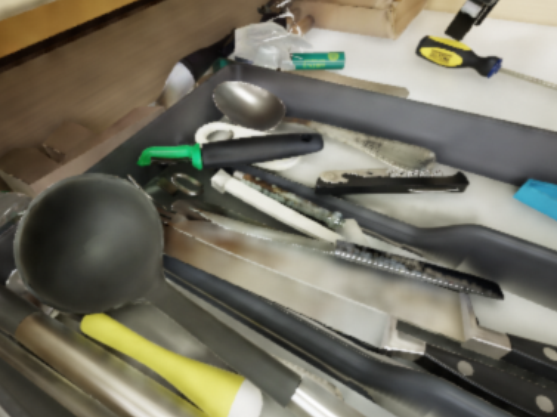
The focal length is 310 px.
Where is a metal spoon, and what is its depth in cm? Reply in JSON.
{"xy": [271, 110], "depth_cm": 33.1}
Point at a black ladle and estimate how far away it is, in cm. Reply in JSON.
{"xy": [71, 224], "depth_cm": 20.0}
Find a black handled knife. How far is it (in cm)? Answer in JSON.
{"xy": [359, 287], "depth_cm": 19.2}
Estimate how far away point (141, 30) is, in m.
0.33
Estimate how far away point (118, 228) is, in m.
0.22
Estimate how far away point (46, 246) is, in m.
0.19
